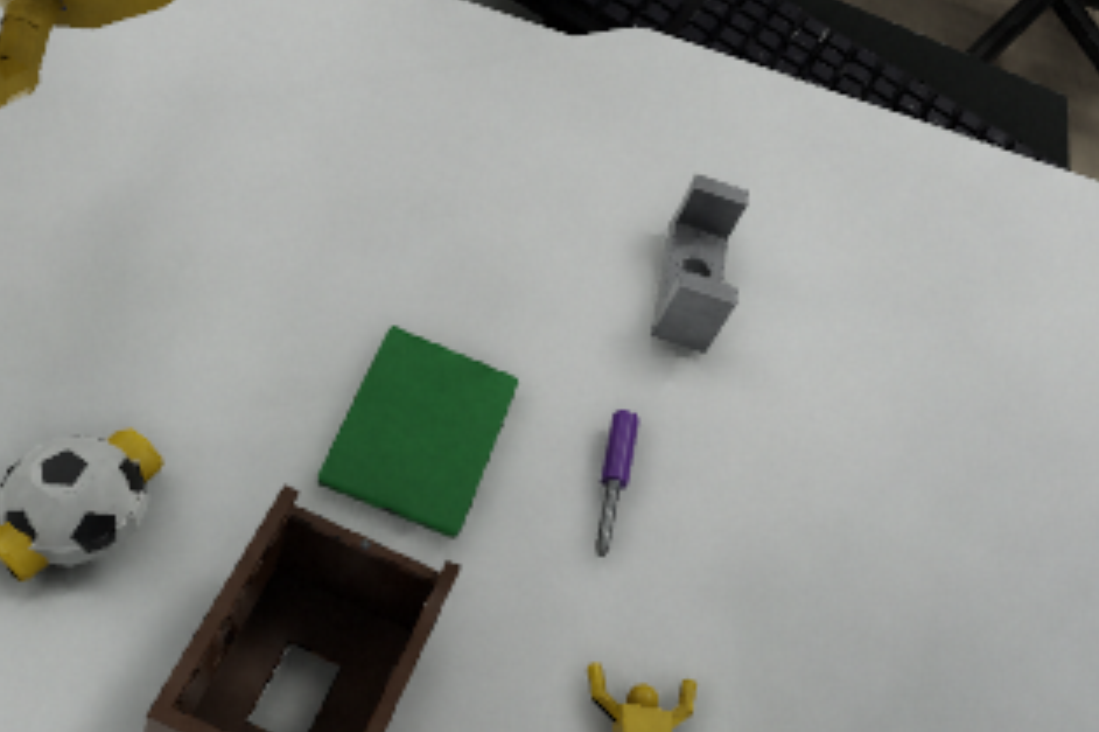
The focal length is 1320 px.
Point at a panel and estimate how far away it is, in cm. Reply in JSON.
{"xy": [439, 436], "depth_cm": 47.1}
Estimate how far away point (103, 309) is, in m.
0.463
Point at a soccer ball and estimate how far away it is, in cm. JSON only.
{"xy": [47, 506], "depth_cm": 39.3}
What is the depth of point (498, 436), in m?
0.486
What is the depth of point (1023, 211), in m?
0.663
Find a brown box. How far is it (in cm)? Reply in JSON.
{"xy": [337, 579], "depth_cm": 41.5}
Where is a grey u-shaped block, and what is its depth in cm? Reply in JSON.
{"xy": [687, 243], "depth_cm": 55.6}
